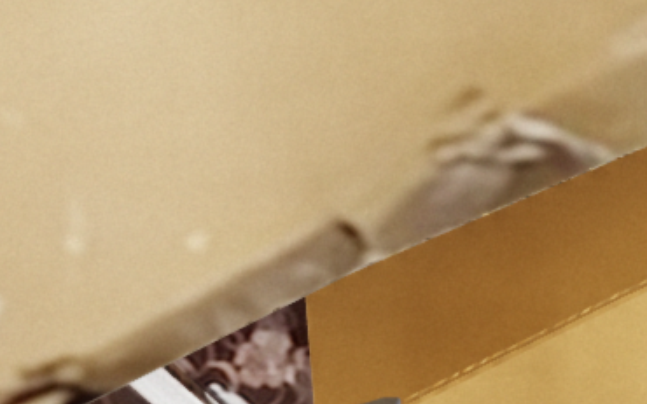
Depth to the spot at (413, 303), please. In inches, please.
14.0 inches
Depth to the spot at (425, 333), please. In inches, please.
13.5 inches
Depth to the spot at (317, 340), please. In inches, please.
14.4 inches
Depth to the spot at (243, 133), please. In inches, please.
11.5 inches
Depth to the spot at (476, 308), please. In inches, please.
13.4 inches
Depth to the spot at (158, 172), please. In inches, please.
11.7 inches
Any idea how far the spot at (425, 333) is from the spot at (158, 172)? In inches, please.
3.2 inches
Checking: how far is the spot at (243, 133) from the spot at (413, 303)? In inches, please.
3.2 inches
